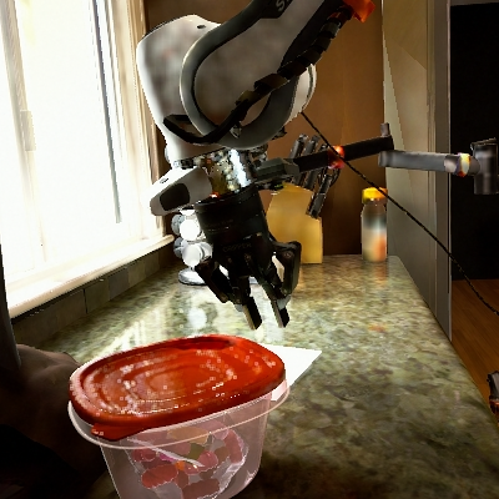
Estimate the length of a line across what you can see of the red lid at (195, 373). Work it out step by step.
Physical span ≈ 15.9 cm
Opposite edges: (73, 408), (273, 352)
Apparent span = √((273 − 73)² + (408 − 352)²) = 208 px
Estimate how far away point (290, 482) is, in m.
0.429
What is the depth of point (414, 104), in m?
1.325
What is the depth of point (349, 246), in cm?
144.2
